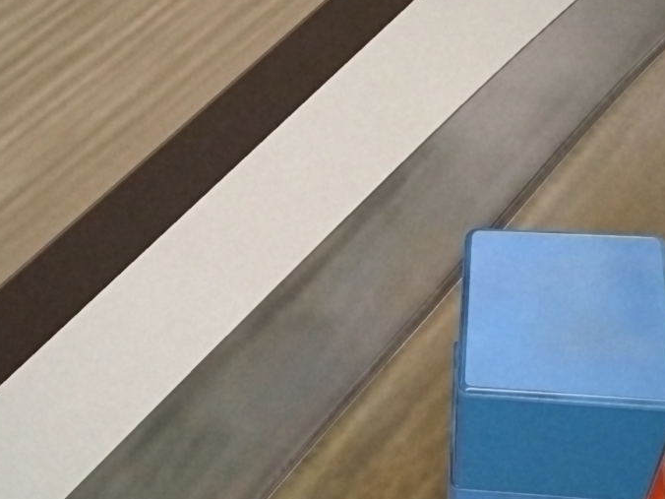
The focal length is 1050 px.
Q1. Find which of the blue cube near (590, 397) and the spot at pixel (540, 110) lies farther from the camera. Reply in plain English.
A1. The spot at pixel (540, 110), by depth.

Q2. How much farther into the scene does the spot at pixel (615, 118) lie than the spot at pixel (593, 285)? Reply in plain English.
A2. Looks like 15.8 centimeters.

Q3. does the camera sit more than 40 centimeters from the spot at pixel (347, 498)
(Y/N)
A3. N.

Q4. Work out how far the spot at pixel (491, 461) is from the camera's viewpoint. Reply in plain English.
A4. It's about 15.6 centimeters away.

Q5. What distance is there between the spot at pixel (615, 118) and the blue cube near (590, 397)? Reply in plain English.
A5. I'd say 18.5 centimeters.

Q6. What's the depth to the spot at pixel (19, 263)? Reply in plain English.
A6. Roughly 12.3 centimeters.

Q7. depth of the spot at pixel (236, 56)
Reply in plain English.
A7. The camera is 14.3 centimeters from the spot at pixel (236, 56).

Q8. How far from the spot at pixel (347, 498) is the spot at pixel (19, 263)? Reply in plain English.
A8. Roughly 13.7 centimeters.

